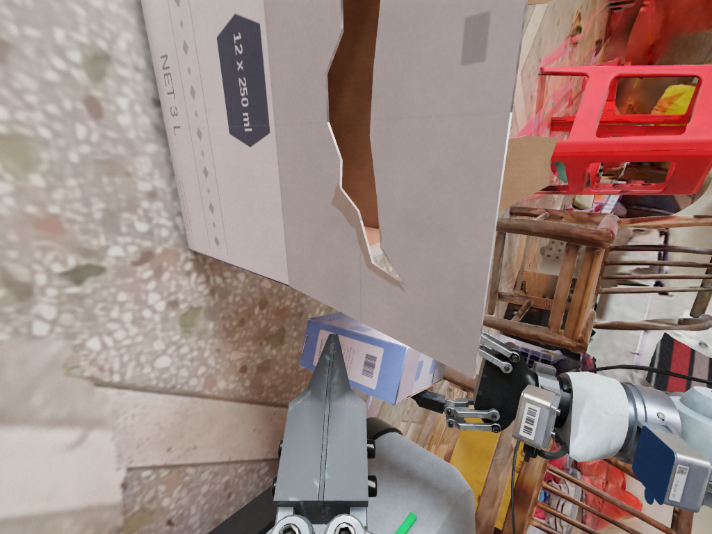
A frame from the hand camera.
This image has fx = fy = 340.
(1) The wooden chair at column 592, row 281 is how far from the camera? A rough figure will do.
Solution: Maybe 0.92 meters.
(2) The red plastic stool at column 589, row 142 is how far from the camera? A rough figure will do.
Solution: Maybe 1.00 meters.
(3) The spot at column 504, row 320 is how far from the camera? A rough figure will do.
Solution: Maybe 1.11 meters.
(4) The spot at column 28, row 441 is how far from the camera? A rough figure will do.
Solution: Maybe 0.28 meters.
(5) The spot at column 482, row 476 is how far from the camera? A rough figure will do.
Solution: Maybe 1.23 meters.
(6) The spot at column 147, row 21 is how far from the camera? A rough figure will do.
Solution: Maybe 0.28 meters.
